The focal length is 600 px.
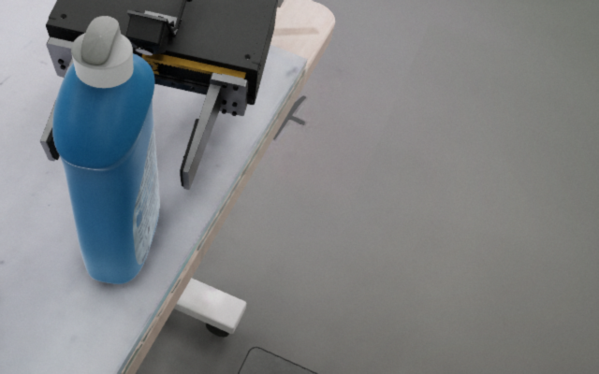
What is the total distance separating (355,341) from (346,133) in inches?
21.39

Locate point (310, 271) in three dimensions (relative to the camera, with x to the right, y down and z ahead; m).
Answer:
(0.022, 0.174, 1.242)

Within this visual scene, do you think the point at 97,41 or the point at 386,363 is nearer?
the point at 97,41

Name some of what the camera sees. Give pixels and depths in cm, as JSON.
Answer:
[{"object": "blue bottle", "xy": [122, 144], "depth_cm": 33.9}]

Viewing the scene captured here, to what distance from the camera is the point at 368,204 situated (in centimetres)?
137.1

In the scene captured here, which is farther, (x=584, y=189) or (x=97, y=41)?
(x=584, y=189)

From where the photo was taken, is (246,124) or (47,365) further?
(246,124)

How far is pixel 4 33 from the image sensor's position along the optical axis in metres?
0.590

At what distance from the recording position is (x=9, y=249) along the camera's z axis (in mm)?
454

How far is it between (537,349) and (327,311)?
433 mm

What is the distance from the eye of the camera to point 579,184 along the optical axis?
4.956 ft

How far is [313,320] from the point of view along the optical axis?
3.864ft

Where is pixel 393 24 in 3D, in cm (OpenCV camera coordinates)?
(27.9, -48.1, 179.0)

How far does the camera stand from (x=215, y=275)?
1204mm

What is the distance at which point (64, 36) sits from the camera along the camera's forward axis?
44.2cm

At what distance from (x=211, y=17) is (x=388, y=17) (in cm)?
144.5

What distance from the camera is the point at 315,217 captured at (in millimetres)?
1327

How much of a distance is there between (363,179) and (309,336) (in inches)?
16.40
